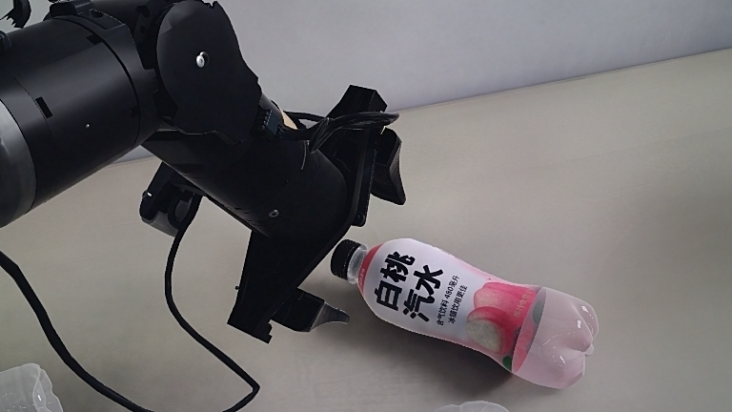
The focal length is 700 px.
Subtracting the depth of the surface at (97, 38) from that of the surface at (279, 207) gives 4 inches.
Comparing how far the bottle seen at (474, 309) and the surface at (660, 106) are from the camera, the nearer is the bottle seen at (474, 309).
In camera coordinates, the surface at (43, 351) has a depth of 22 inches.
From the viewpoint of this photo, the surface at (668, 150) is 28 inches away.
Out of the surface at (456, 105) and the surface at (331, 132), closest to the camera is the surface at (331, 132).
